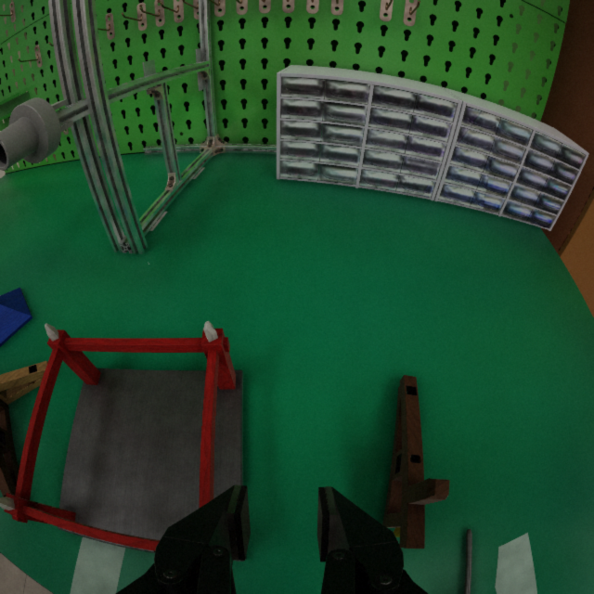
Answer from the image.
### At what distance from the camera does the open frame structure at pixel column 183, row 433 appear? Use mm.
253 mm.

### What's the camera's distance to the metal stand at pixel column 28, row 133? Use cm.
17.8 cm.

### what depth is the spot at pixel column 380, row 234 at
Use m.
0.483 m.

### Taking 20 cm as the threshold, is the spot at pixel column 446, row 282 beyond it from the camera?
Yes.

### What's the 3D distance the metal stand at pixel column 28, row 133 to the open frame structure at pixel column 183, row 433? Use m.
0.322 m.

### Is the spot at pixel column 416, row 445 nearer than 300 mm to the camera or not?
Yes.

